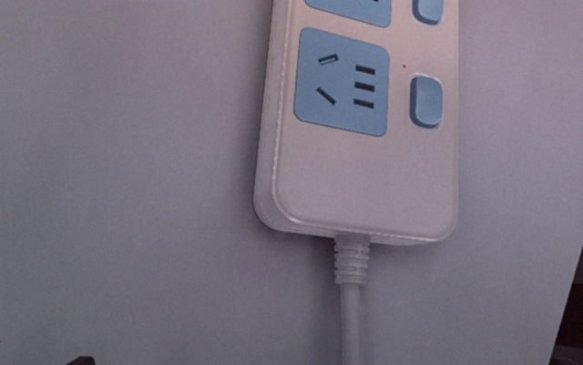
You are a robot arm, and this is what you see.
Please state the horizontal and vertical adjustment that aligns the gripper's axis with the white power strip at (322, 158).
To center the white power strip at (322, 158) on the tool axis, the gripper moves 0.2 cm to the right and 2.9 cm up.
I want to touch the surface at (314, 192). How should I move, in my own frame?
It needs 0.0 cm to the left, 1.9 cm up and 5.8 cm forward.
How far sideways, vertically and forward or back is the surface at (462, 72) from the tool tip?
6.8 cm to the right, 4.3 cm up and 14.3 cm forward in the hand's frame.
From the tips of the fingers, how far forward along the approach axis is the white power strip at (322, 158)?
The white power strip at (322, 158): 6.5 cm.
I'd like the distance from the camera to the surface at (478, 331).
It's about 19.5 cm away.
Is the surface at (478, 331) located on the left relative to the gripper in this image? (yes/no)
no
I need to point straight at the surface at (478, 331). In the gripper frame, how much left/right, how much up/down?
Aligning the claw with the surface at (478, 331) in the gripper's frame takes 6.8 cm to the right and 5.0 cm down.
